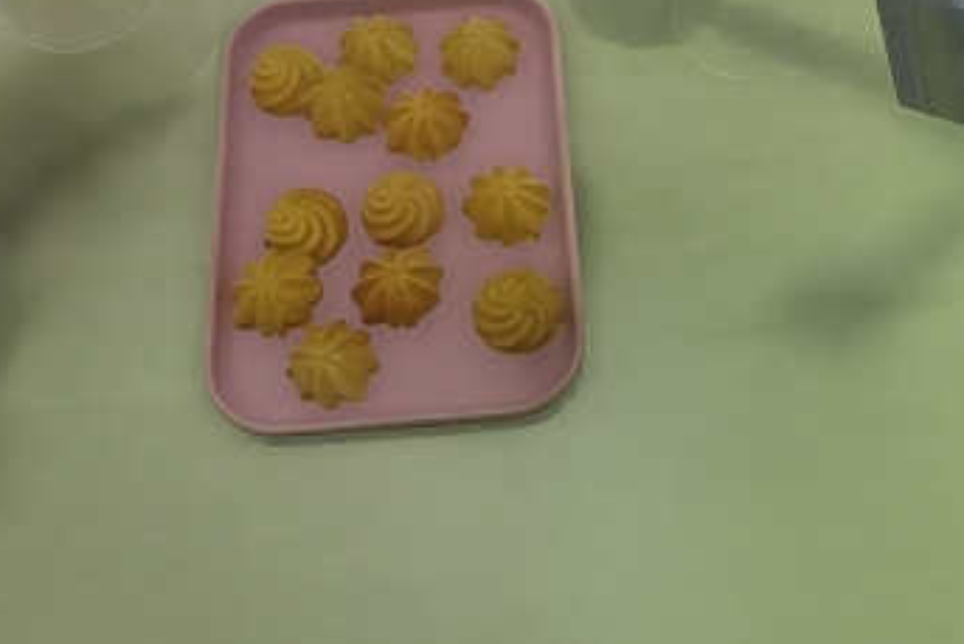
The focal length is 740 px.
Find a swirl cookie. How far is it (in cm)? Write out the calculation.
Position in the image: (271, 68)
Opposite edges: (266, 112), (298, 48)
Apparent size = sqrt((298 - 266)^2 + (112 - 48)^2) = 72 px
Real size: about 3.7 cm
Depth = focal length * real size / apparent size = 740 * 3.7 / 72 = 38.0 cm
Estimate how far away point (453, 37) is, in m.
0.374
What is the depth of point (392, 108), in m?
0.364
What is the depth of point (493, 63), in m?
0.374
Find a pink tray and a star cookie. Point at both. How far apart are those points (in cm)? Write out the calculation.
Pink tray: at (453, 381), depth: about 33.6 cm
Star cookie: at (394, 277), depth: about 33.6 cm
Difference in the image plane: about 5.4 cm
Depth difference = 33.6 - 33.6 = 0.0 cm
Total distance = sqrt(difference in the image plane^2 + depth difference^2) = sqrt(5.4^2 + 0.0^2) = 5.4 cm
